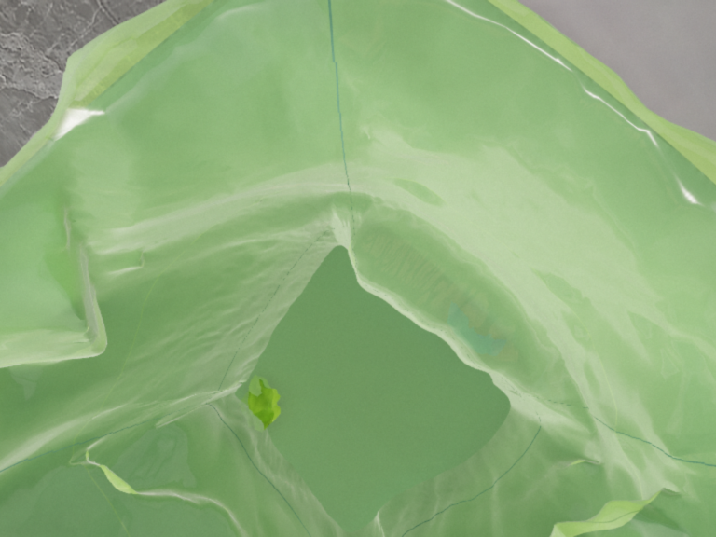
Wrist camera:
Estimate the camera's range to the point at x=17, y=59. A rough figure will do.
39 centimetres

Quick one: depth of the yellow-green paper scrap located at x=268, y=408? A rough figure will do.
34 centimetres

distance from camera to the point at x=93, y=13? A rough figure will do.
39 centimetres

